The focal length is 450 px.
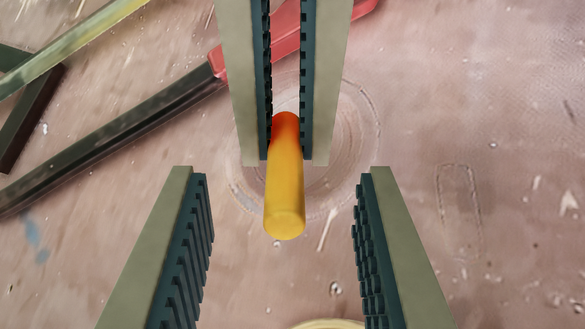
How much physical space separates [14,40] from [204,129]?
267 millimetres

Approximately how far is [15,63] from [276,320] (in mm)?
360

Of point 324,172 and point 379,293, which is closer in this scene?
point 379,293

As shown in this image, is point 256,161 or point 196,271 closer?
point 196,271

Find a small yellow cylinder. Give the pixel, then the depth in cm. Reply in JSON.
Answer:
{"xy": [283, 192], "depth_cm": 9.6}

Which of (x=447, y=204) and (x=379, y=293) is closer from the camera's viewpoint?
(x=379, y=293)

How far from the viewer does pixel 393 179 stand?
93 mm

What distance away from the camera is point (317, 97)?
104mm

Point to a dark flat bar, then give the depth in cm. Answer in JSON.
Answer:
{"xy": [15, 141], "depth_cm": 37.7}

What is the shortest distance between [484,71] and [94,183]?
0.281m

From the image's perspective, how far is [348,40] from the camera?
29.8 centimetres

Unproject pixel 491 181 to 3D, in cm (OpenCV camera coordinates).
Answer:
(10.4, 0.9, 23.5)

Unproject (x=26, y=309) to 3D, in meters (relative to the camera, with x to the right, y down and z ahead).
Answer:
(-0.192, 0.105, 0.324)

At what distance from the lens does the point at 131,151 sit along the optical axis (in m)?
0.337

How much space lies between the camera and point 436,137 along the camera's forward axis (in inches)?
9.99

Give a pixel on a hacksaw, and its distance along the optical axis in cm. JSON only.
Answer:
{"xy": [109, 133], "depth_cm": 32.6}

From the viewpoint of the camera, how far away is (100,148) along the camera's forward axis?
32.8cm

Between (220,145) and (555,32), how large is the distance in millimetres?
213

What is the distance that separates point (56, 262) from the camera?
32.8 centimetres

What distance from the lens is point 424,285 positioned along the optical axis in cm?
7.1
